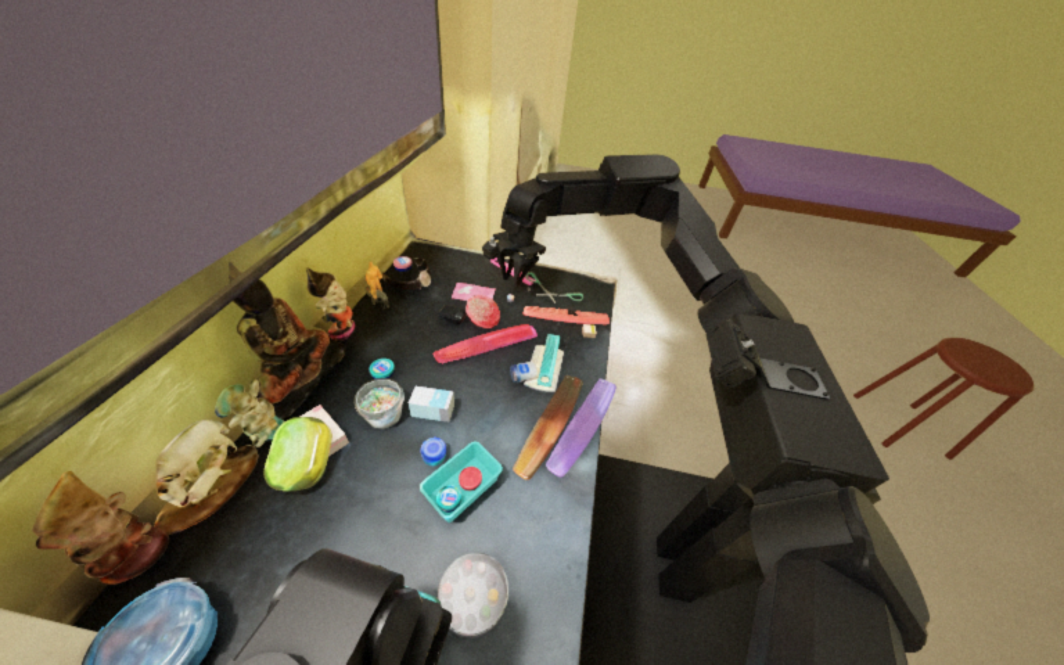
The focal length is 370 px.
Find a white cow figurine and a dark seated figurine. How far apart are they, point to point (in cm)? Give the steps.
White cow figurine: at (205, 470), depth ≈ 50.3 cm
Dark seated figurine: at (293, 355), depth ≈ 61.4 cm
Difference in the image plane ≈ 15.4 cm
Depth difference = 61.4 - 50.3 = 11.1 cm
Total distance = √(difference in the image plane² + depth difference²) = √(15.4² + 11.1²) = 19.0 cm
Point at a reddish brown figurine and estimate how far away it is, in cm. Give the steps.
Pixel: (101, 532)
Opposite edges: (45, 500), (155, 562)
Size in the image = √((155 - 45)² + (562 - 500)²) = 126 px
True size ≈ 14.4 cm
Depth = focal length × true size / size in the image = 370 × 14.4 / 126 = 42.3 cm
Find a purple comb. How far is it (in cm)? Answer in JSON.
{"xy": [578, 427], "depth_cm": 66.6}
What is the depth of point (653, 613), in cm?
96.4
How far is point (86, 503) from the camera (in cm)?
39.6
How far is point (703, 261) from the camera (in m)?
0.705
